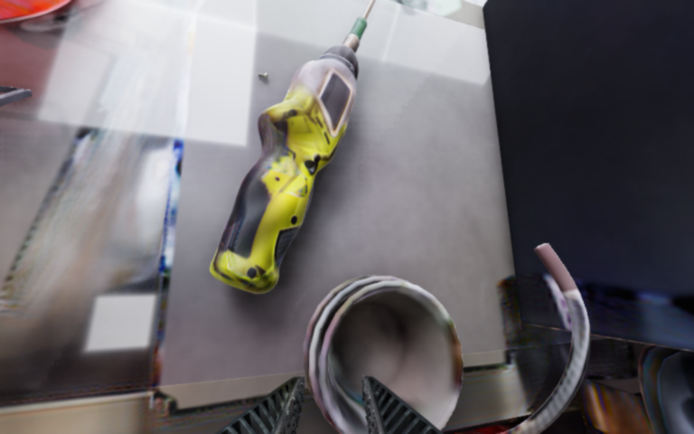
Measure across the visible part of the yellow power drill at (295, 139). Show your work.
Actual size ≈ 5.9 cm
Opposite edges: (257, 122), (333, 156)
Apparent size = √((333 - 257)² + (156 - 122)²) = 83 px
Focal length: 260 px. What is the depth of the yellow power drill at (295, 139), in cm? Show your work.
Depth = focal length · actual size / apparent size = 260 · 5.9 / 83 = 18.5 cm
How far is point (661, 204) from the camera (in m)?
0.172
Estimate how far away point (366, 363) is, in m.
0.177
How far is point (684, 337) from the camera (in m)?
0.156
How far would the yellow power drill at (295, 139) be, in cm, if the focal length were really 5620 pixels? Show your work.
Depth = focal length · actual size / apparent size = 5620 · 5.9 / 83 = 399.5 cm
